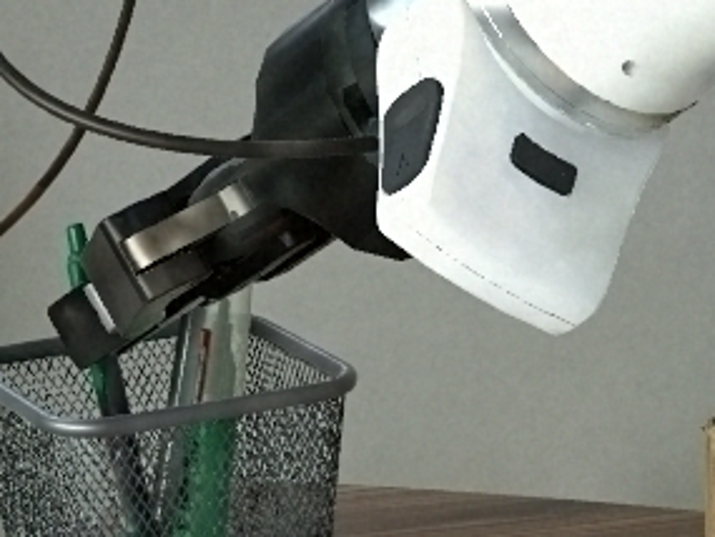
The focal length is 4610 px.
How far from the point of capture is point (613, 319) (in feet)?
10.721

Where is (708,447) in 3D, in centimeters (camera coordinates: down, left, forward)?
(5.0, -9.8, 128.8)

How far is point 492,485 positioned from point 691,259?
0.772 ft

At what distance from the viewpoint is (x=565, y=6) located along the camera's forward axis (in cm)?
118.8

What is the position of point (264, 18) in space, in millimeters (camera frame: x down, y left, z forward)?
(-163, 61, 3012)

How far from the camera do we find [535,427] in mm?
3233

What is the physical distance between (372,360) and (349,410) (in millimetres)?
38

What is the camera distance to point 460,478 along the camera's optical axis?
10.474ft

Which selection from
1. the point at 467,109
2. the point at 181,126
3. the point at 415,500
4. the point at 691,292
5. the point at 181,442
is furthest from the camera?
the point at 691,292

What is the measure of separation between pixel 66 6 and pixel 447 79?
5.664ft

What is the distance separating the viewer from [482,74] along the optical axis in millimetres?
1197

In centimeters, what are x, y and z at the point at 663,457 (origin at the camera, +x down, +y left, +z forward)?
(13.7, -22.1, 332.3)

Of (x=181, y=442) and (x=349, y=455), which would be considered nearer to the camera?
(x=181, y=442)

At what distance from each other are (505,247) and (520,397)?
6.667 feet

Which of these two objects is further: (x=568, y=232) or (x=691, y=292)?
(x=691, y=292)

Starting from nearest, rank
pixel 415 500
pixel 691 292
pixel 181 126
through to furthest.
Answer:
pixel 415 500, pixel 181 126, pixel 691 292

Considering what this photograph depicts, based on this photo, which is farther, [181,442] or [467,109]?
[181,442]

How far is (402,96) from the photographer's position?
120.5 centimetres

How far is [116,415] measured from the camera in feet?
4.506

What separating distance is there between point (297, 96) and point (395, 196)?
7.7 centimetres

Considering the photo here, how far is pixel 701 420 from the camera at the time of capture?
334.3cm

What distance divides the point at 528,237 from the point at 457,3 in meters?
0.064

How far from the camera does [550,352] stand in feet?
10.602
